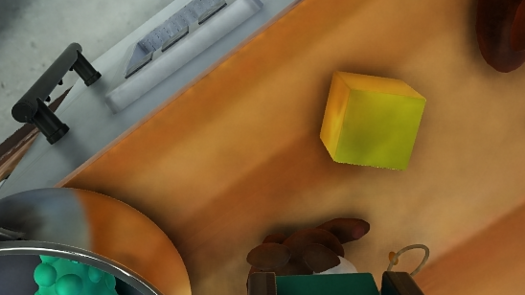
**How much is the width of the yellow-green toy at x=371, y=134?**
3.8 centimeters

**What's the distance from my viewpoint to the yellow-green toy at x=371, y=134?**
22.7 centimeters

